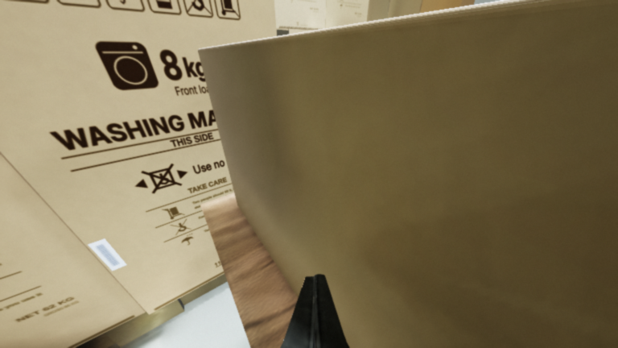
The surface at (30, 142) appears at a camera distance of 38.9 cm.
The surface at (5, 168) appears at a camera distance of 39.6 cm.
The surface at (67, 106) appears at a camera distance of 39.8 cm.
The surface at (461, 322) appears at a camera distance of 5.8 cm.
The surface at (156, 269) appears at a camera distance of 65.7 cm.
